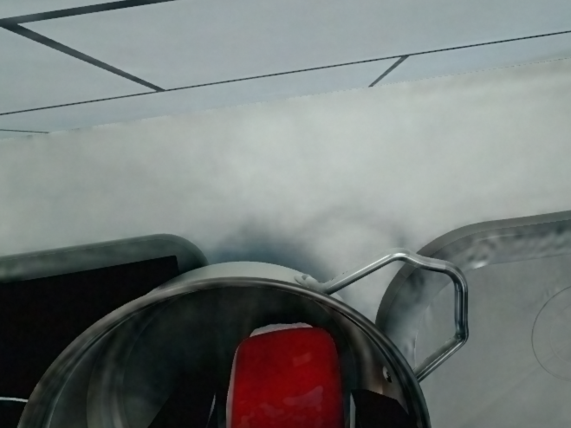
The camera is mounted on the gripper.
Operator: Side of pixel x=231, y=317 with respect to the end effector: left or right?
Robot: left
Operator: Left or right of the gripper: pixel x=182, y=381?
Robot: left
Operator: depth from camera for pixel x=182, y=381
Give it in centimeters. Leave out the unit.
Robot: 10.6
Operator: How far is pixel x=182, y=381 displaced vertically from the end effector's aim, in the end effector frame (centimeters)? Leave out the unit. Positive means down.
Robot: -0.3
